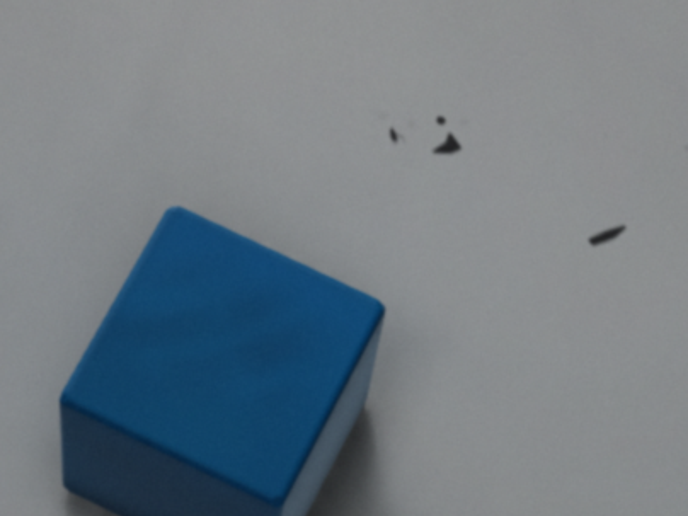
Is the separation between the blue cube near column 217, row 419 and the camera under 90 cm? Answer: Yes.
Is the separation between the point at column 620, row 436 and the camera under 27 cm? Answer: No.
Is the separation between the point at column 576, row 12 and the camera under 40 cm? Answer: No.
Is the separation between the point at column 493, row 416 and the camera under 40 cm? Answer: No.
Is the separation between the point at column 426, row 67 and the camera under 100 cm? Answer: Yes.
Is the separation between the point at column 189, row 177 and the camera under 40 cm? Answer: No.
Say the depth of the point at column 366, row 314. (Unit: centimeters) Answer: 58.8 cm.
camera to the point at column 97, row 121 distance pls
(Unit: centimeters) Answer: 65.8 cm.
